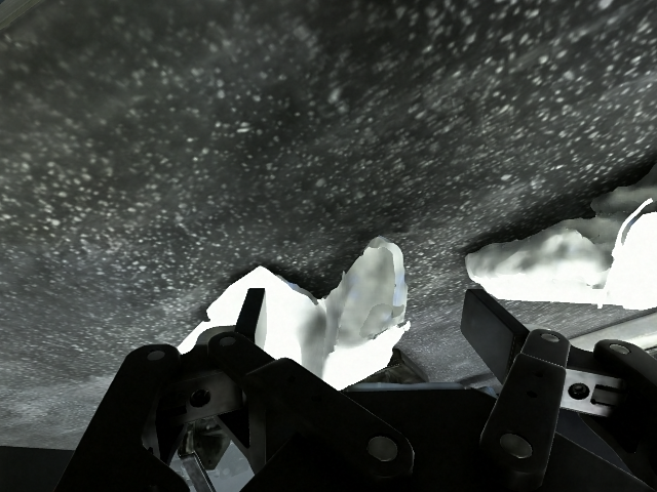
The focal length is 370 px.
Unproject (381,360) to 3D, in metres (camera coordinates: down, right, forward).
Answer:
(0.047, 0.022, 0.153)

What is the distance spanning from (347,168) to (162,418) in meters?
0.105

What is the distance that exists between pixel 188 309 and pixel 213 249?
0.212 ft

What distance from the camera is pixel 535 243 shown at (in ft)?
0.563

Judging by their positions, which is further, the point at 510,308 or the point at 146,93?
the point at 510,308

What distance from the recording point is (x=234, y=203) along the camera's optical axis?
6.07 inches

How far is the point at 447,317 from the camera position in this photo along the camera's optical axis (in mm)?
285

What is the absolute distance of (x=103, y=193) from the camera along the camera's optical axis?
14.1 cm

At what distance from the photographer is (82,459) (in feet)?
0.228

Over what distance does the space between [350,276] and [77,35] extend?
0.104 metres

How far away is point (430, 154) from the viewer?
0.146m

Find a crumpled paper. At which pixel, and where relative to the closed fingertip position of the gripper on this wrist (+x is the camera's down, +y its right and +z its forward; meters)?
[607, 276], offset (-0.010, 0.101, -0.017)

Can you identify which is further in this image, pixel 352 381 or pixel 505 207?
pixel 505 207

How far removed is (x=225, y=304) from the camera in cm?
19.1

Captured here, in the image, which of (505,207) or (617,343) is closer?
(617,343)

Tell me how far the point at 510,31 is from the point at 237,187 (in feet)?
0.346

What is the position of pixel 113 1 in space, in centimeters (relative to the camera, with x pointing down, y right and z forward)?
(-6.0, -5.3, 9.1)

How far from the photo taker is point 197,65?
0.106 metres
